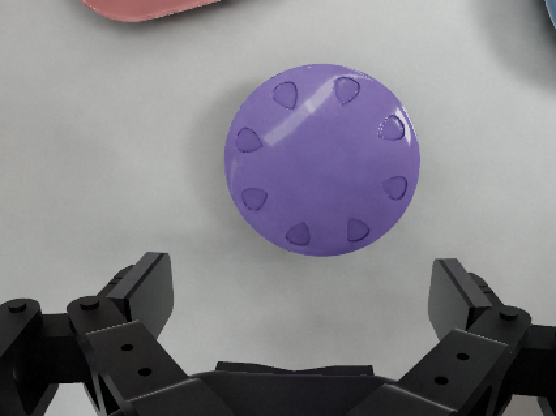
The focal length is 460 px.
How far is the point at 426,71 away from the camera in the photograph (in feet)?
0.697

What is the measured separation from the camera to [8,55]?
0.228 metres

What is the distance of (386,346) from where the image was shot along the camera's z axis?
0.836ft

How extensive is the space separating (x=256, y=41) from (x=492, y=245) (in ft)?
0.541

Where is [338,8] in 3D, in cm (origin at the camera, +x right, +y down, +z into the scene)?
(2.9, -9.6, 20.8)

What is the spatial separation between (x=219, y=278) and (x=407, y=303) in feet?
0.342

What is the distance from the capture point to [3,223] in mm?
257

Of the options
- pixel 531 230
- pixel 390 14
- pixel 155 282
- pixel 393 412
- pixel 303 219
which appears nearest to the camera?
pixel 393 412

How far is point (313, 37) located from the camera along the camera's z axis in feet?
0.699

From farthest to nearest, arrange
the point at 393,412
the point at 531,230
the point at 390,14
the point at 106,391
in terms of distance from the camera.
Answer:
1. the point at 531,230
2. the point at 390,14
3. the point at 106,391
4. the point at 393,412

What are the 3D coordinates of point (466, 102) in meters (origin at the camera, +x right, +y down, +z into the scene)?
(0.094, -0.052, 0.215)

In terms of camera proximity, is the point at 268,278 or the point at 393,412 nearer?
the point at 393,412

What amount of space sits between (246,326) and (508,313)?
18.1 cm

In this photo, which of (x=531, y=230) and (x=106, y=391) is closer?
(x=106, y=391)

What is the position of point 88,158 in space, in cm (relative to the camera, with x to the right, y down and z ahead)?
(-10.5, -2.6, 24.0)

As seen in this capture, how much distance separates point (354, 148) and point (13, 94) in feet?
0.651

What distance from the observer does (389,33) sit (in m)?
0.209

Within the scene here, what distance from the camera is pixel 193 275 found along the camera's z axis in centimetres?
25.3

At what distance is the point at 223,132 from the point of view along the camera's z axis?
0.754 ft

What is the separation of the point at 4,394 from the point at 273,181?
12.2 centimetres

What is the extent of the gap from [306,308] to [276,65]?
0.427ft

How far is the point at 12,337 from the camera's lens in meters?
0.089

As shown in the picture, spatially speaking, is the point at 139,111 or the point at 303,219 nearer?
the point at 303,219
